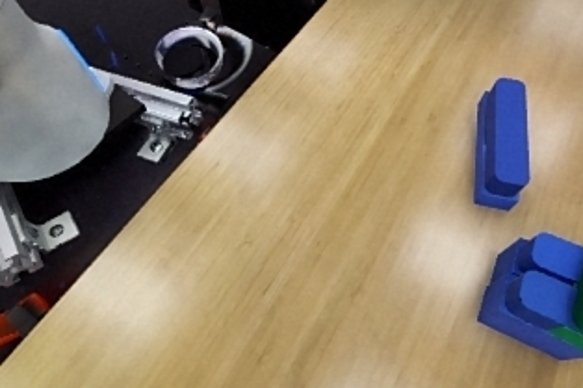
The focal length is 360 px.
How long would a straight line from the long blue toy brick at (511, 153) to the blue toy brick at (507, 307) be, in cm? -> 13.4
What distance is the blue toy brick at (507, 307) from the camera at, in cm? -> 24.4
I need the width of the long blue toy brick at (511, 153). [cm] -> 4.8
